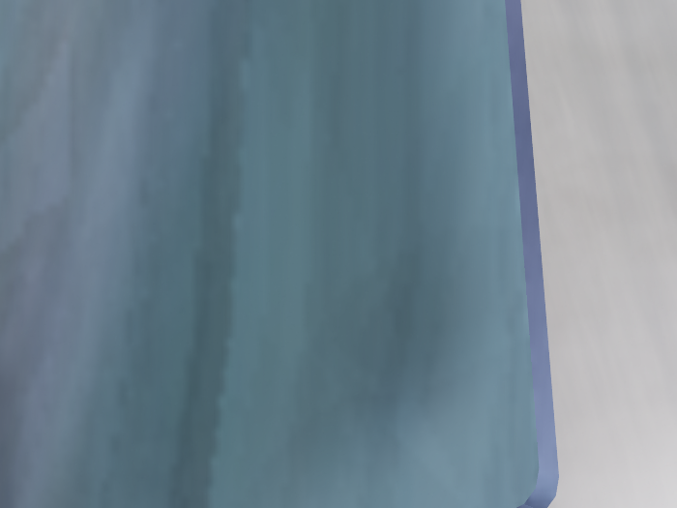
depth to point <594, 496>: 28.1 cm
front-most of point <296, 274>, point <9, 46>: Point <296, 274>
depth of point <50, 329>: 8.4 cm
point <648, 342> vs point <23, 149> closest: Point <23, 149>
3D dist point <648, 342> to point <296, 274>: 27.3 cm
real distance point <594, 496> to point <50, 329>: 21.7 cm
